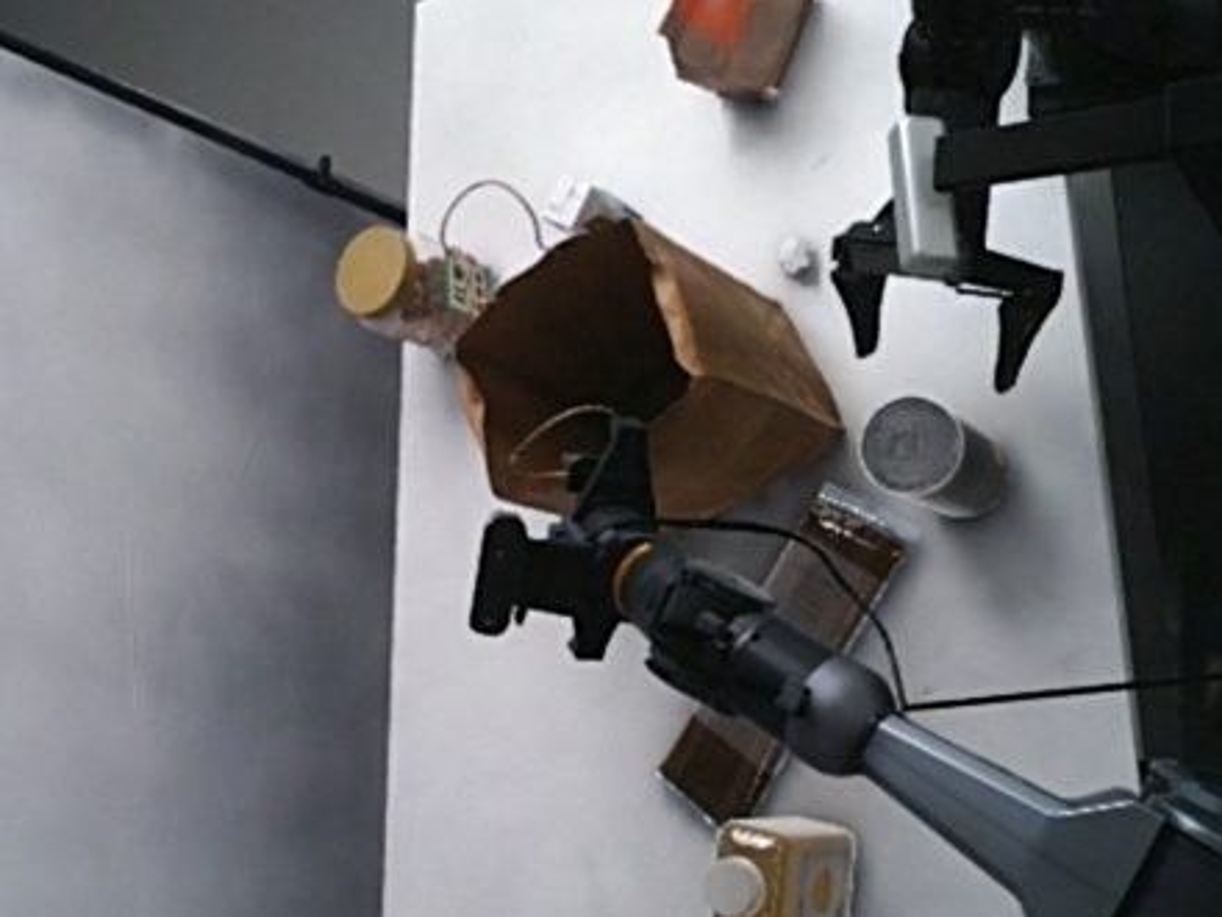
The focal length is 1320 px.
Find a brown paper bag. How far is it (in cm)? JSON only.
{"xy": [562, 390], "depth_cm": 123.4}
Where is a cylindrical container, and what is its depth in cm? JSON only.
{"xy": [928, 468], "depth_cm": 95.2}
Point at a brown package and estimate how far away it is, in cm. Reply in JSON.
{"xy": [704, 29], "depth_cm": 118.3}
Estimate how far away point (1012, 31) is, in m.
0.864
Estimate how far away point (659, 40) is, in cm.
136.3
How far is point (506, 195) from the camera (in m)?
1.445
